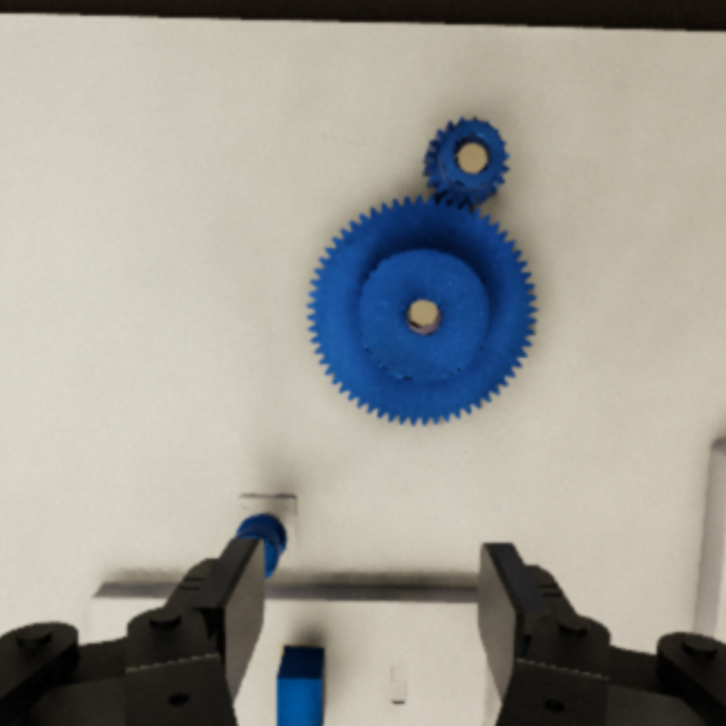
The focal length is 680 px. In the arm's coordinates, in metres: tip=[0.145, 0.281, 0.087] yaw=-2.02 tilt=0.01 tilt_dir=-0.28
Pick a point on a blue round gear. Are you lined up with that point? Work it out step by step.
Blue round gear: pixel (483, 273)
Going straight down, the gripper lands at: (373, 516)
Gap right in the image ≈ 0.028 m
Gap up in the image ≈ 0.071 m
Image right, in the arm's axes = (cos(yaw), sin(yaw)) = (cos(-2.02), sin(-2.02)) = (-0.434, -0.901)
Image up, in the arm's axes = (-sin(yaw), cos(yaw)) = (0.901, -0.434)
Move = gap right · image right + gap up · image up = 0.028 · (-0.434, -0.901) + 0.071 · (0.901, -0.434) = (0.052, -0.056) m
New position = tip + move = (0.145, 0.281) + (0.052, -0.056) = (0.197, 0.225) m
Length of the move = √(0.052² + (-0.056)²) = 0.076 m
Lined up (within 0.02 m)? 0.076 ≥ 0.02, so no
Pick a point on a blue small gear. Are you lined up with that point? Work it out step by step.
Blue small gear: pixel (443, 179)
Going straight down, the gripper lands at: (373, 516)
Gap right in the image ≈ 0.016 m
Gap up in the image ≈ 0.095 m
Image right, in the arm's axes = (cos(yaw), sin(yaw)) = (cos(-2.02), sin(-2.02)) = (-0.434, -0.901)
Image up, in the arm's axes = (-sin(yaw), cos(yaw)) = (0.901, -0.434)
Move = gap right · image right + gap up · image up = 0.016 · (-0.434, -0.901) + 0.095 · (0.901, -0.434) = (0.079, -0.056) m
New position = tip + move = (0.145, 0.281) + (0.079, -0.056) = (0.224, 0.225) m
Length of the move = √(0.079² + (-0.056)²) = 0.097 m
Lined up (within 0.02 m)? 0.097 ≥ 0.02, so no
